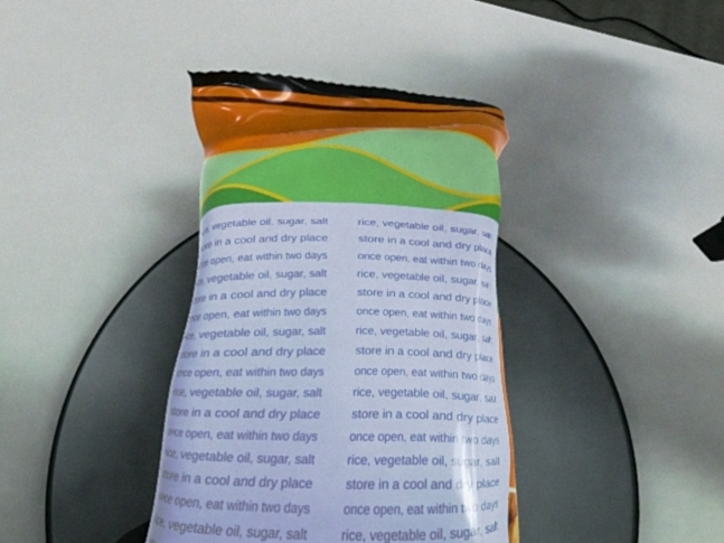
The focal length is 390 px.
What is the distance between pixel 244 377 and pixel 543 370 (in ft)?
0.453

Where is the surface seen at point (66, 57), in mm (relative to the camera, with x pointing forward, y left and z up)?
(269, 206, 148)

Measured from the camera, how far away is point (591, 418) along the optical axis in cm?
16.1

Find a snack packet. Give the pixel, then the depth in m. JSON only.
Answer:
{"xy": [387, 372], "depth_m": 0.089}

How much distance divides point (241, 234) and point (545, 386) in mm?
144

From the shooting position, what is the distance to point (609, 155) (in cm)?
25.0

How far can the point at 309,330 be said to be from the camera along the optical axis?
0.299 feet

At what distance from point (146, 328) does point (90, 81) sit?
7.79 inches

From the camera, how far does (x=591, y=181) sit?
0.239 m

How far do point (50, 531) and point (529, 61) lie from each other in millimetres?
363

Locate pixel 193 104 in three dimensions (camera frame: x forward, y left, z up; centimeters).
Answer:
(13.0, 5.7, 5.5)

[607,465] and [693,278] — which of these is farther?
[693,278]

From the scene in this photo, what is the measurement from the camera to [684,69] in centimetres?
28.7

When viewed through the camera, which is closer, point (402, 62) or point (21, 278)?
point (21, 278)

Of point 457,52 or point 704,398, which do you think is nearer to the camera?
point 704,398

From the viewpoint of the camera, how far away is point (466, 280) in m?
0.099

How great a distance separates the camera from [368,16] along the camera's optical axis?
0.990ft

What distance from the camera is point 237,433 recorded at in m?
0.082
